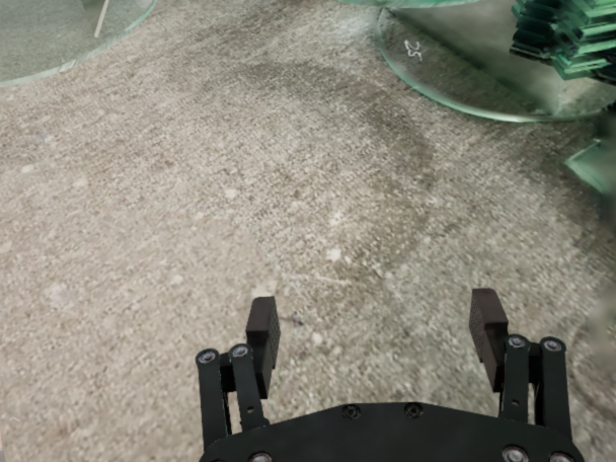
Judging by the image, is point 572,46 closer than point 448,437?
No

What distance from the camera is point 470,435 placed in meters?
0.116

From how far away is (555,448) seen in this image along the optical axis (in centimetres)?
11.0

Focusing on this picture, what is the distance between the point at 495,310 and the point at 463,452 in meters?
0.058

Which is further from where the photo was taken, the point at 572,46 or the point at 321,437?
the point at 572,46

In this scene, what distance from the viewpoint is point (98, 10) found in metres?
0.420

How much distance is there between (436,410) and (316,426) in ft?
0.102

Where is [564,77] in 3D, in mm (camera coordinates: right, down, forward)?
(171, -102, 311)

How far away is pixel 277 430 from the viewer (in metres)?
0.123

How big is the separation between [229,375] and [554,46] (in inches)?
11.97

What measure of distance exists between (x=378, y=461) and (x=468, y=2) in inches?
15.03

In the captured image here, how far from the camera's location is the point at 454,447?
113mm

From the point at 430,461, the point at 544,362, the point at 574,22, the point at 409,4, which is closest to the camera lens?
the point at 430,461

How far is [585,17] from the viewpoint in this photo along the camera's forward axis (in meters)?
0.280

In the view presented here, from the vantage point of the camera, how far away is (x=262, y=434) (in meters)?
0.122

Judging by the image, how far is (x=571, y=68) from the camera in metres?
0.313

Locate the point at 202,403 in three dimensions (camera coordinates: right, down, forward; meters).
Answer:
(-0.030, 0.049, 0.137)

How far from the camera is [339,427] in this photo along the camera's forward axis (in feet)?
0.399

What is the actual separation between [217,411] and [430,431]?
57mm

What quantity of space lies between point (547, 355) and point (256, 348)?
0.089m

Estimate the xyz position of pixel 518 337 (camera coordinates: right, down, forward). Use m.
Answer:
(0.065, 0.033, 0.146)

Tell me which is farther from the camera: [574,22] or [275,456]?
[574,22]

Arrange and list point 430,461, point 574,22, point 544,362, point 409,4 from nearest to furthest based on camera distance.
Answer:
point 430,461 → point 544,362 → point 574,22 → point 409,4
